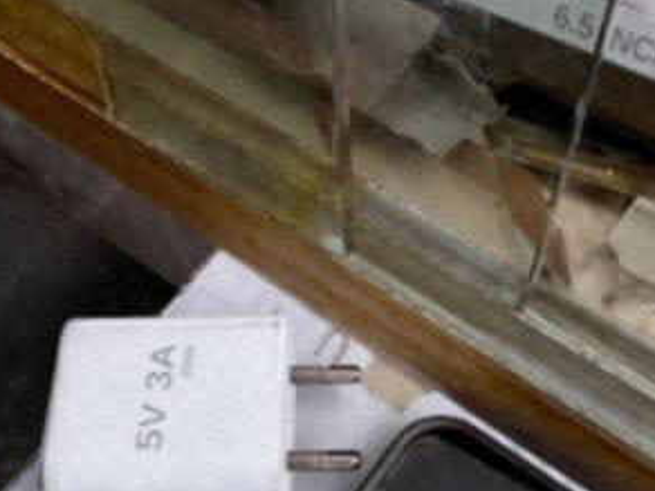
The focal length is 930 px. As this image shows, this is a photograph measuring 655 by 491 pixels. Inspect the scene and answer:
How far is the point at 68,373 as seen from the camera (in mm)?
190

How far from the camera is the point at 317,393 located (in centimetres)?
21.6

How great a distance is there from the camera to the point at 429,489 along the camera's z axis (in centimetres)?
20.1

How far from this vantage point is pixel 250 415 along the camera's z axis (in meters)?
0.183

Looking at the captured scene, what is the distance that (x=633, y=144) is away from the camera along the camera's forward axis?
214 millimetres

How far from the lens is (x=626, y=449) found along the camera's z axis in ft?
0.598

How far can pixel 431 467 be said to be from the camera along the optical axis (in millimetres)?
203
